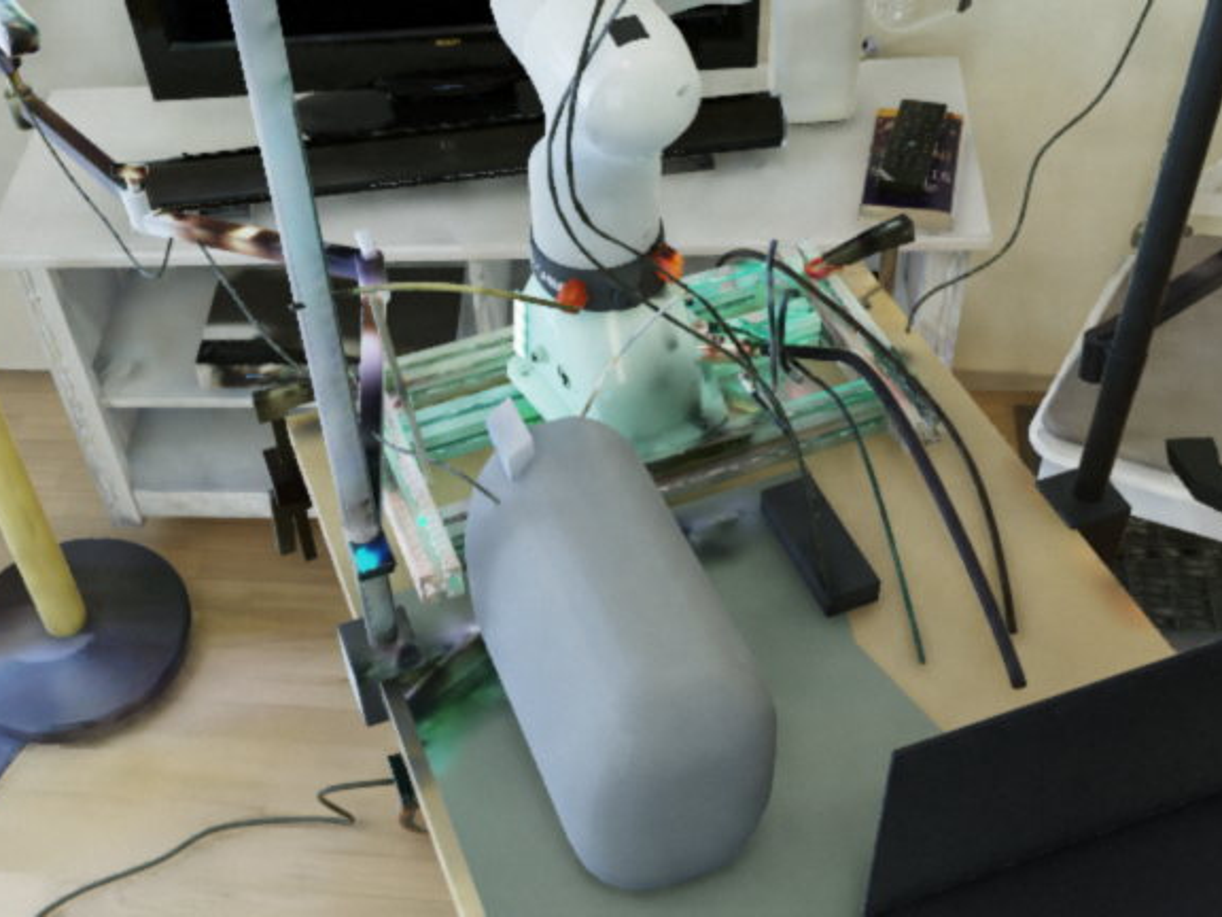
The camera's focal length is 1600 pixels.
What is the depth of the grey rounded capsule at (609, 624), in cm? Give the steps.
True size ≈ 35.3 cm
Edges: (521, 418), (713, 867)
Size in pixels = √((713 - 521)² + (867 - 418)²) = 488 px
Distance from the camera = focal length × true size / size in pixels = 1600 × 35.3 / 488 = 115.7 cm
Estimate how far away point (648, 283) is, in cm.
138.5
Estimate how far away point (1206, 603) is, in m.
2.23
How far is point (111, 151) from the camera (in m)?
2.14
